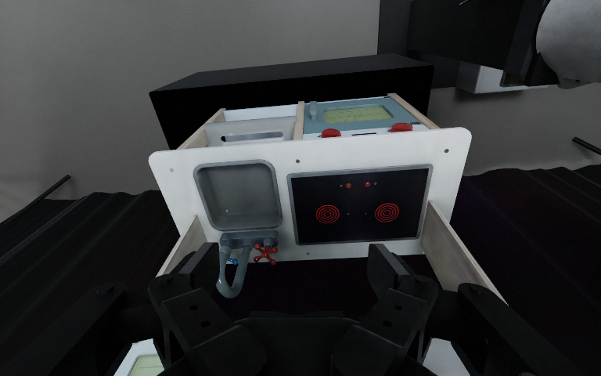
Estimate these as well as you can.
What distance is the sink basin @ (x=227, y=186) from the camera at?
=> 23in
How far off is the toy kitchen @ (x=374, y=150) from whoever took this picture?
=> 19in
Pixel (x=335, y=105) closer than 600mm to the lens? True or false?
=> false
